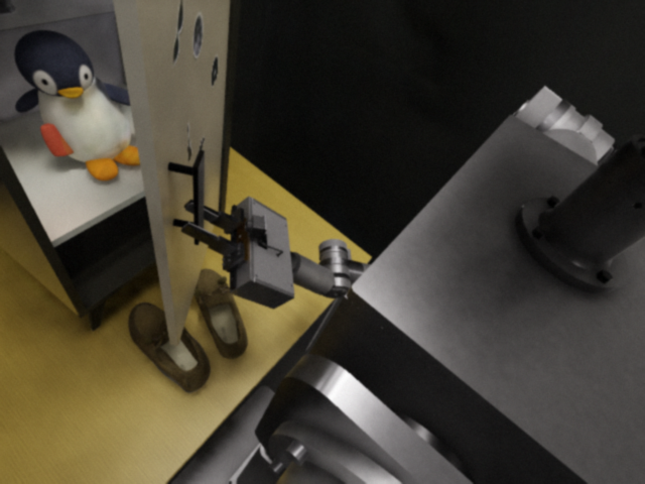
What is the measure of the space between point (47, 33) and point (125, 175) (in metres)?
0.24

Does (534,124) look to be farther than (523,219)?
Yes

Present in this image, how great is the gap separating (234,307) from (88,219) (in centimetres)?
37.1

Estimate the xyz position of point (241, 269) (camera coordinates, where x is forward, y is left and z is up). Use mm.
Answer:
(487, 110, -37)

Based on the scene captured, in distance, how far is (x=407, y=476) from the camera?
14.5cm

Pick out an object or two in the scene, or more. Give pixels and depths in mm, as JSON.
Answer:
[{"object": "penguin plush", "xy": [97, 124], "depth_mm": 606}, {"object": "brown fuzzy slipper", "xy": [145, 316], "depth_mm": 805}]

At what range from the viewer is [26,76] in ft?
1.72

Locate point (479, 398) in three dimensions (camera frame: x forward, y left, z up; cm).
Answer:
(15.3, -6.7, -6.7)

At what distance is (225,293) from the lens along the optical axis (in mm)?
873

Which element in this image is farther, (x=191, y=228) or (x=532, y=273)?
(x=191, y=228)

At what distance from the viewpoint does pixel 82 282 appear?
737 mm

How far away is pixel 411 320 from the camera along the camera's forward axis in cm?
16.6

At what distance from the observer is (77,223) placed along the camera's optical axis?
23.38 inches

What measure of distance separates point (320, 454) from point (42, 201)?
2.164 feet

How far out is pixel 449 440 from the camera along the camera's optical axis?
0.603 ft

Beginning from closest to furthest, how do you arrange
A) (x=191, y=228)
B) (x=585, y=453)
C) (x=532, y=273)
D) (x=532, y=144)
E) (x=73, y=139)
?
(x=585, y=453)
(x=532, y=273)
(x=532, y=144)
(x=191, y=228)
(x=73, y=139)

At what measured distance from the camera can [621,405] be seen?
0.547 feet

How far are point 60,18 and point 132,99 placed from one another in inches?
21.67
